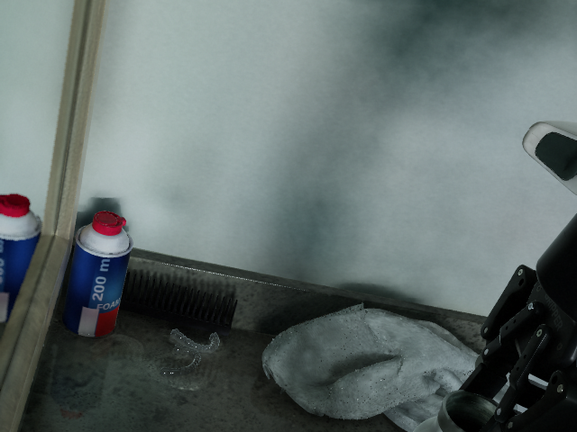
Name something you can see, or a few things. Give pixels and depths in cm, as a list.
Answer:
- blue shaving foam can (97, 299): 104.0 cm
- clear aligner (171, 373): 104.1 cm
- black comb (186, 318): 111.9 cm
- light grey towel (394, 350): 103.7 cm

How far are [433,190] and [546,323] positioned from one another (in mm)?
523

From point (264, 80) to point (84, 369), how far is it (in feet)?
1.243

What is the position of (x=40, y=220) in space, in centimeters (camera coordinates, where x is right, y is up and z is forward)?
(-21.9, -0.4, 80.6)

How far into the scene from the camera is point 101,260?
101.2cm

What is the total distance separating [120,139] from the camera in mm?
1039

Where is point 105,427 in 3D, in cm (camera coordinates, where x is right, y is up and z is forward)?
(-19.0, -22.0, 95.2)

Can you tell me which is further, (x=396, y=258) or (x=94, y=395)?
(x=396, y=258)

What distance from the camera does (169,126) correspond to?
103.3cm

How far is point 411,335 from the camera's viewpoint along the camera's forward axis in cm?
104.4

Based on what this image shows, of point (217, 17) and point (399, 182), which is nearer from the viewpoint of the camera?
point (217, 17)

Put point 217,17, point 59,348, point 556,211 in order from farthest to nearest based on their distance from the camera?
point 556,211 > point 59,348 > point 217,17

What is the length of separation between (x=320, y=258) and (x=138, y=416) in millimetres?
298

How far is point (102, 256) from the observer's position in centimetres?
100.8

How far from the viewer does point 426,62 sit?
3.299ft

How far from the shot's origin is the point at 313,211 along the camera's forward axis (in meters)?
1.094

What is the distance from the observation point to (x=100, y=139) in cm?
103.9

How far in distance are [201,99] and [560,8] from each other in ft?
1.316
